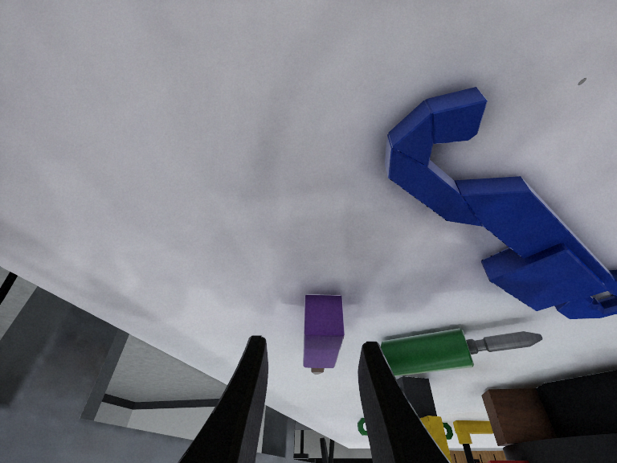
estimated 3D distance, the spot at (42,318) to the purple block located at (316,321) - 16.5 centimeters
the purple block located at (316,321) camera distance - 11.7 centimeters
the spot at (42,318) z-depth - 16.9 centimeters
spatial distance the spot at (279,449) to the spot at (49,374) - 39.1 centimeters
estimated depth of the spot at (524,433) - 21.7 centimeters
the spot at (524,433) to the spot at (60,379) dist - 30.7 centimeters
distance to the spot at (279,449) minus distance to the spot at (49,374) - 28.5 centimeters
